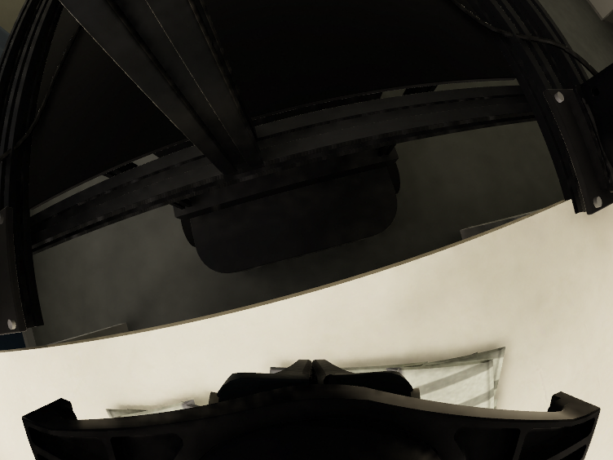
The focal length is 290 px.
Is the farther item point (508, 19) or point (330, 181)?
point (330, 181)

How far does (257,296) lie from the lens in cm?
92.0

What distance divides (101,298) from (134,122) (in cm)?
103.8

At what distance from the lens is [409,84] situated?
0.662ft

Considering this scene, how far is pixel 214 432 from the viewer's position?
42 mm

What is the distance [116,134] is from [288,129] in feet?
0.48

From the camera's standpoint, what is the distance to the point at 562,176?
0.628ft

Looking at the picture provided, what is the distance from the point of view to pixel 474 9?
21.6 centimetres

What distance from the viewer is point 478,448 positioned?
4.6cm

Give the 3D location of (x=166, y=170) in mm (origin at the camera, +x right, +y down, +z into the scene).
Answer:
(-109, -47, 207)

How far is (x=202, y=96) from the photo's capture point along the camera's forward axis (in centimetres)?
11.2

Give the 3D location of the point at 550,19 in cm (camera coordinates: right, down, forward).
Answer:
(28.2, -24.1, 18.8)

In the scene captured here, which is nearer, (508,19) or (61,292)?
(508,19)

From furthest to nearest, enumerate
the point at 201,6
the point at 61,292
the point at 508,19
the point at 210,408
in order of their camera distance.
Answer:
the point at 61,292
the point at 508,19
the point at 201,6
the point at 210,408

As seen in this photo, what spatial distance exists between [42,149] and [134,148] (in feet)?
0.43

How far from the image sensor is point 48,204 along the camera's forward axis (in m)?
0.97

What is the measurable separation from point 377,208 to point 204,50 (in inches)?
27.71

